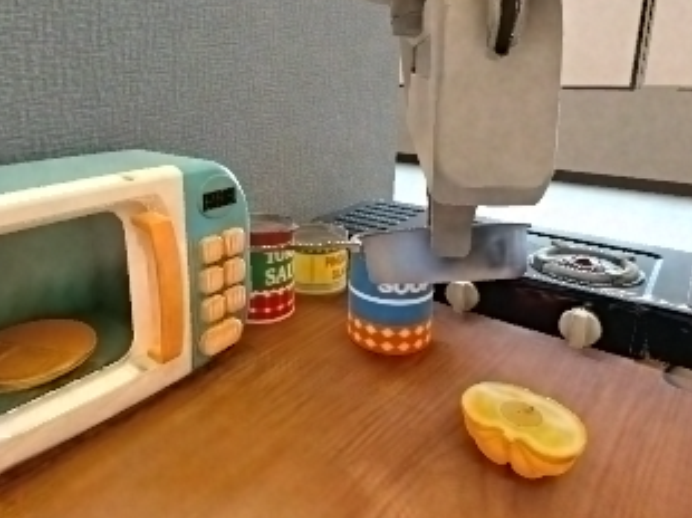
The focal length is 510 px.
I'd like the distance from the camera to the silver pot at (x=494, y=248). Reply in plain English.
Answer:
I'd estimate 0.276 metres.
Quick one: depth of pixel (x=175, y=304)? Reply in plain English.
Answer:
I'd estimate 0.315 metres.
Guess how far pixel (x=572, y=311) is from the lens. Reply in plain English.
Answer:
Around 0.435 metres.
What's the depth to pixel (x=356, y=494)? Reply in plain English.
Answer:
Depth: 0.285 metres.
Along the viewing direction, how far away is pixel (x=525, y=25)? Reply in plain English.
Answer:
Its depth is about 0.148 metres.
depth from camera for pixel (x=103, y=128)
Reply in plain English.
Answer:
It's about 0.379 metres away.
